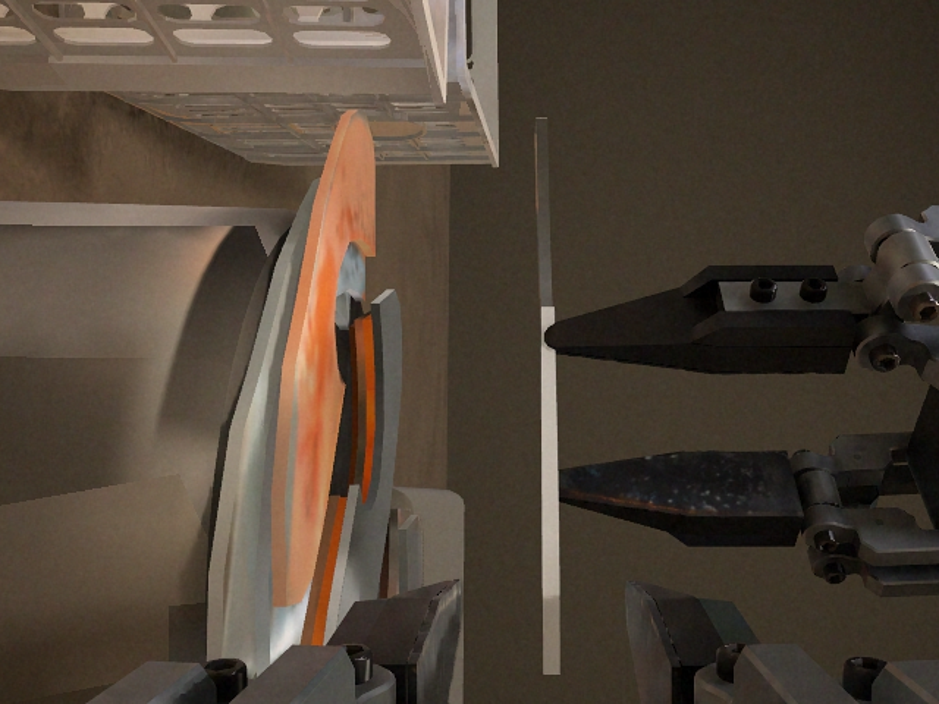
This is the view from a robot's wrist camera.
<question>How far are the tips of the gripper jaws from point (28, 236)? (Unit: m) No need to be exact. Number only.</question>
<answer>0.16</answer>
<question>How far ahead of your fingertips is point (743, 537), counting only the way the gripper faces? (Unit: m) No need to be exact. Number only.</question>
<answer>0.05</answer>
<question>Estimate the left/right move needed to align the gripper with point (72, 370). (Unit: m) No need to be exact.</question>
<answer>left 0.10</answer>
<question>side-to-side offset of point (743, 537) from fingertips
(Unit: m) No need to be exact.</question>
<answer>right 0.05</answer>
